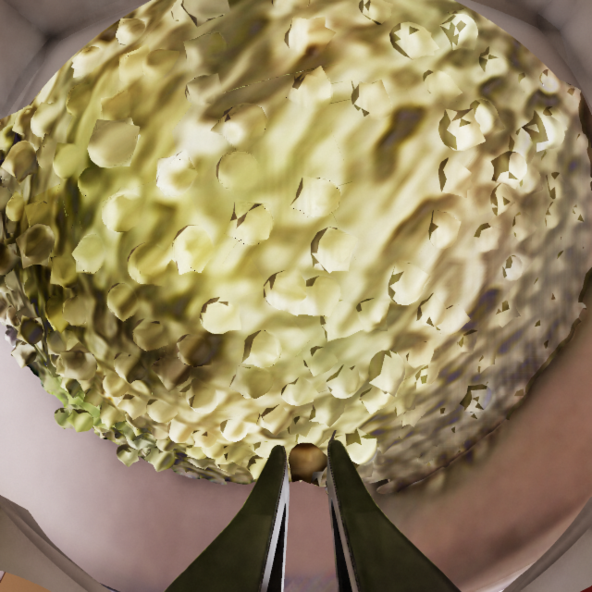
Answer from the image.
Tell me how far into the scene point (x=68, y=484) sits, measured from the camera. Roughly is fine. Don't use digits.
six inches
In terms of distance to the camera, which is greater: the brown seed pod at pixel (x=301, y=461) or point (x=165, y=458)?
point (x=165, y=458)
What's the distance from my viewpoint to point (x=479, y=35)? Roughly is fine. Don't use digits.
three inches
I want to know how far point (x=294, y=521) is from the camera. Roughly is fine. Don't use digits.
seven inches
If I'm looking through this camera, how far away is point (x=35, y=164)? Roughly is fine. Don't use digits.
three inches
